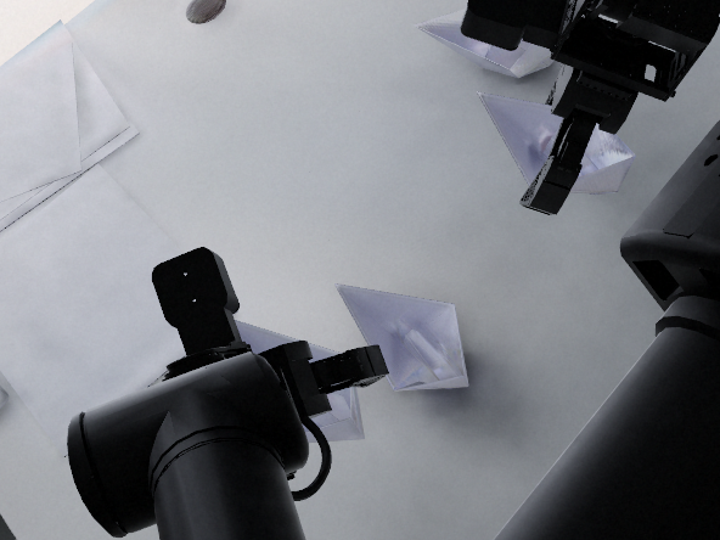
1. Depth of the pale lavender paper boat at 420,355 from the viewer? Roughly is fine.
approximately 1.20 m
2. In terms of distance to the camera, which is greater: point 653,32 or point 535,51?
point 535,51
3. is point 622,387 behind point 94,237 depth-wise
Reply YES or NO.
NO
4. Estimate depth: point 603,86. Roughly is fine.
approximately 1.05 m
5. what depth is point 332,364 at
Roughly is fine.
approximately 1.01 m
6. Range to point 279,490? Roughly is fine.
approximately 0.72 m
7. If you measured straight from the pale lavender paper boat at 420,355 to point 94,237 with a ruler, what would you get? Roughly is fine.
approximately 0.44 m
